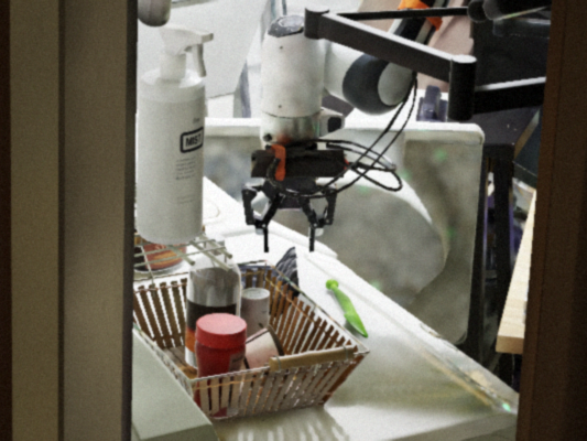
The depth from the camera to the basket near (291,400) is 3.2 metres.
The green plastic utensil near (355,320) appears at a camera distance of 3.4 metres.
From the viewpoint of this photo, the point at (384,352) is 3.4 metres away.
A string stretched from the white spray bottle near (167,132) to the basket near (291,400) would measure 0.5 metres.
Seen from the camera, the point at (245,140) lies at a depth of 4.4 metres.
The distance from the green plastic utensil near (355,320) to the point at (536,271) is 1.8 metres.
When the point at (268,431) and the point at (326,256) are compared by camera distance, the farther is the point at (326,256).
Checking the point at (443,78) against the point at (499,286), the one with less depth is the point at (443,78).
